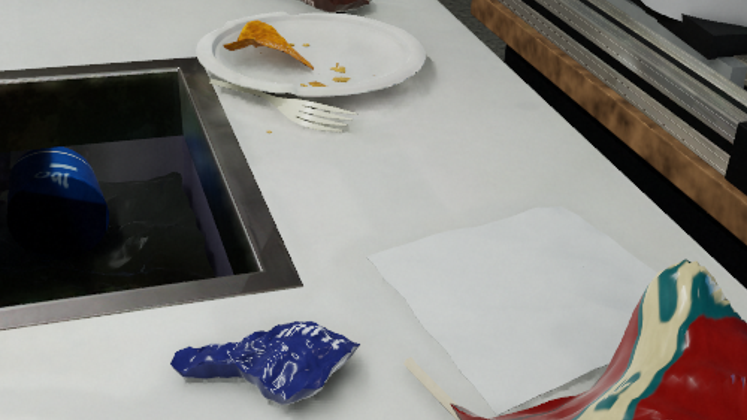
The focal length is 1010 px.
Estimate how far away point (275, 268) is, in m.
0.47
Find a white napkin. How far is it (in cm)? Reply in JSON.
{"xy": [516, 329], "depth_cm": 44.2}
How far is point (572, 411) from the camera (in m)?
0.38
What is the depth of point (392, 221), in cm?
51.8
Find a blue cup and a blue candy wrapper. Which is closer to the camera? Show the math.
Blue cup: pixel (60, 195), depth ≈ 106.6 cm
Blue candy wrapper: pixel (284, 374), depth ≈ 39.2 cm
Comparison: 39.2 < 106.6
Answer: blue candy wrapper
